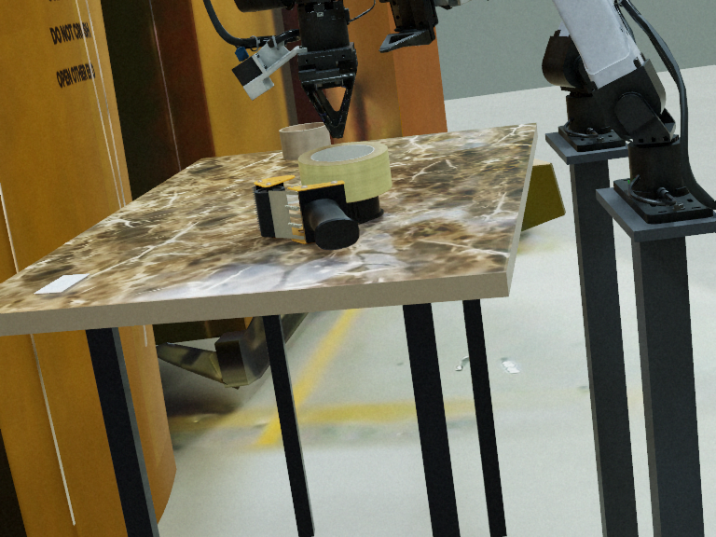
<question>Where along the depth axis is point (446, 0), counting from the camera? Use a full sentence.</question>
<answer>Relative to the camera, point (446, 0) sits at a depth of 1.51 m.</answer>
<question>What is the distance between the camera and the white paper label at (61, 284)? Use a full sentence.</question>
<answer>The distance between the camera and the white paper label at (61, 284) comes out to 1.32 m.</answer>
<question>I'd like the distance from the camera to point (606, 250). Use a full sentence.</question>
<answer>Point (606, 250) lies at roughly 1.77 m from the camera.</answer>
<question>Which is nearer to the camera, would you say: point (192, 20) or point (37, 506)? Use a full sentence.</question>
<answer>Of point (192, 20) and point (37, 506), the camera is closer to point (37, 506).</answer>
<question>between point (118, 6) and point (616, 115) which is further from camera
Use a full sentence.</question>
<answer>Looking at point (118, 6) and point (616, 115), the one further back is point (118, 6).</answer>
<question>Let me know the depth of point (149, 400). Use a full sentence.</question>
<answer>Point (149, 400) is at a depth of 2.40 m.</answer>
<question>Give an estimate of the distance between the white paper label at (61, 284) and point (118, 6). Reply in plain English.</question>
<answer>Straight-line distance, the white paper label at (61, 284) to point (118, 6): 1.57 m.</answer>
